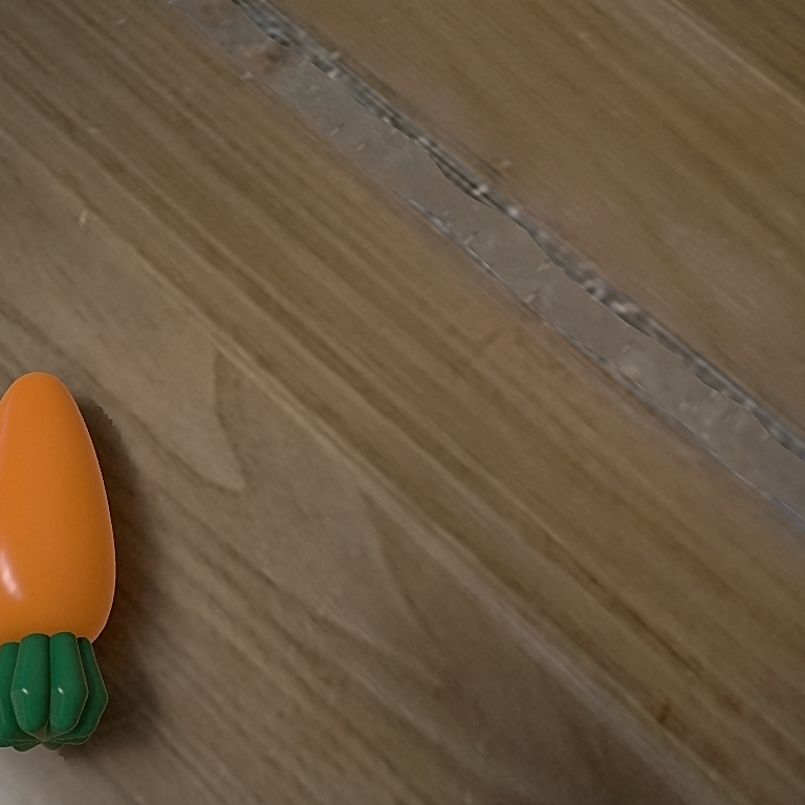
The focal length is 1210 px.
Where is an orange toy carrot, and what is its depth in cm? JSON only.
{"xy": [35, 484], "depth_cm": 27.6}
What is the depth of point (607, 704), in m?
0.29
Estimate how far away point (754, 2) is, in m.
0.37
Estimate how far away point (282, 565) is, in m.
0.30
